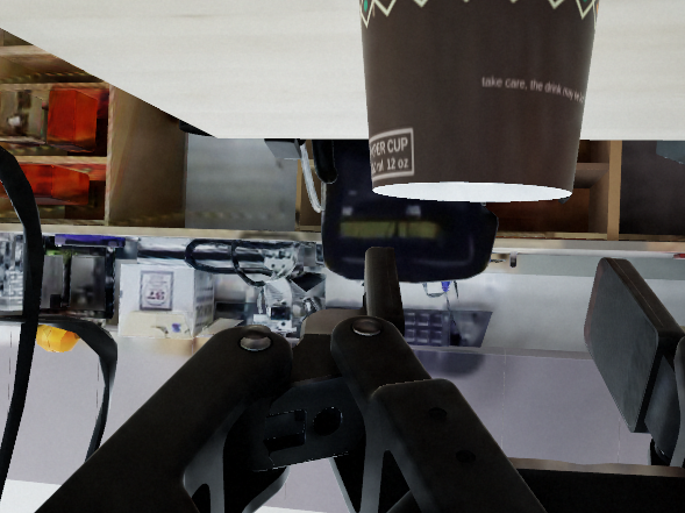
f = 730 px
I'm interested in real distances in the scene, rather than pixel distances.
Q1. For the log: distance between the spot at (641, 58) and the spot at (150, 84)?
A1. 43.5 cm

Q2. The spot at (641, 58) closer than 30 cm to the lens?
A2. No

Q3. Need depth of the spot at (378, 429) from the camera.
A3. 10.1 cm

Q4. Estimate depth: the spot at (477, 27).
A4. 19.8 cm

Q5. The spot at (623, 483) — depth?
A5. 9.4 cm

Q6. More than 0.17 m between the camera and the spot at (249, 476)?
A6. No

